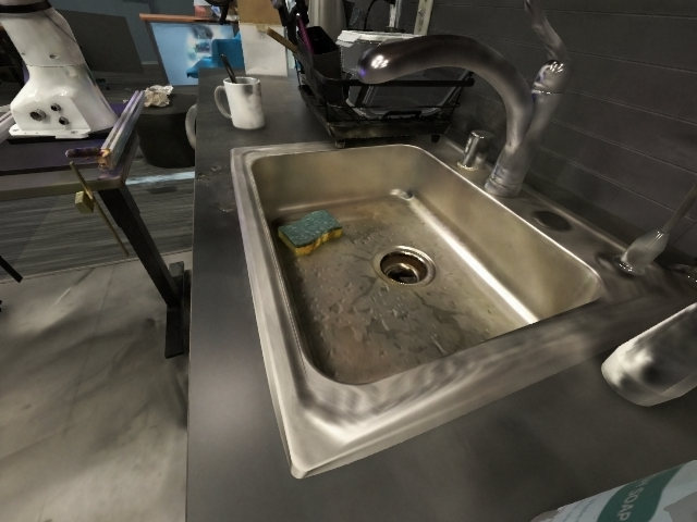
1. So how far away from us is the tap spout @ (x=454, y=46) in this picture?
about 31.5 cm
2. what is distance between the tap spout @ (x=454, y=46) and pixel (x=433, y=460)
about 40.0 cm
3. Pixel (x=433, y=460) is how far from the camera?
about 19.1 cm
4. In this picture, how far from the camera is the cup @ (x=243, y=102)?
about 59.3 cm
